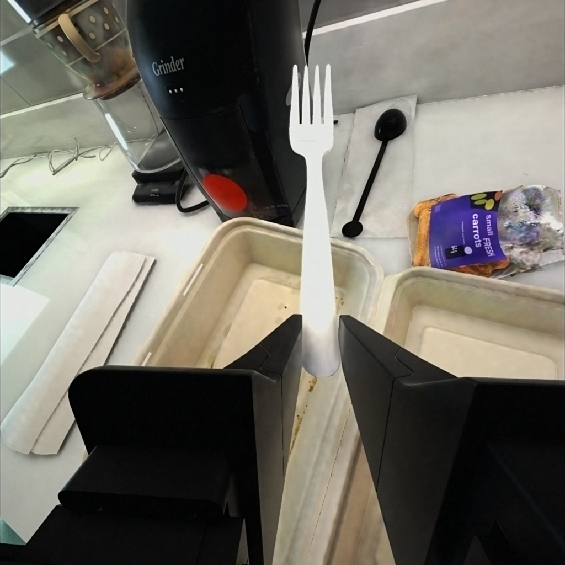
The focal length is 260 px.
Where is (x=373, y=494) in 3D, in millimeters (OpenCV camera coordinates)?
(60, 138, 172)

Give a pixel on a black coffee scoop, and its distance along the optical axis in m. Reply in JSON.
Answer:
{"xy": [393, 128], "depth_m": 0.336}

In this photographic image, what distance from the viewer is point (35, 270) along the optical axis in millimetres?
453

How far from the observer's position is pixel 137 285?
1.120ft

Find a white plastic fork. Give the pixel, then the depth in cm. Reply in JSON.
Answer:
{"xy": [324, 321], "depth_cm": 11.5}

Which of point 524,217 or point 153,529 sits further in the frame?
point 524,217

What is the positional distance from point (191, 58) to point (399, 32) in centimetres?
27.7

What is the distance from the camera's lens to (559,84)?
307 millimetres

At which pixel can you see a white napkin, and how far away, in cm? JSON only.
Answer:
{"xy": [358, 166], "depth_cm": 33.8}

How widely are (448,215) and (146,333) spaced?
334 mm

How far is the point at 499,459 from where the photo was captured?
0.116 ft

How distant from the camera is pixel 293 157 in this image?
272 millimetres

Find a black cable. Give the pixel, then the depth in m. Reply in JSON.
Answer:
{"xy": [181, 208], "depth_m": 0.388}

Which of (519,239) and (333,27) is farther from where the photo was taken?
(333,27)

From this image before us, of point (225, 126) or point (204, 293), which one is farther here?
point (204, 293)

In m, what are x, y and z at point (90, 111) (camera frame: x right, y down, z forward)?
(-0.408, -0.364, 0.562)

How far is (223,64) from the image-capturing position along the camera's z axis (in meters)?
0.181

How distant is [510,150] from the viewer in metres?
0.284

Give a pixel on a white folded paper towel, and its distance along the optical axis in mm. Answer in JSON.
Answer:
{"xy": [44, 411], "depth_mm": 277}

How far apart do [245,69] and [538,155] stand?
0.301m

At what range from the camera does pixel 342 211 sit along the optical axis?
309 millimetres

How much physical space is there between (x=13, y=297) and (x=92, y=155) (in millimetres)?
372
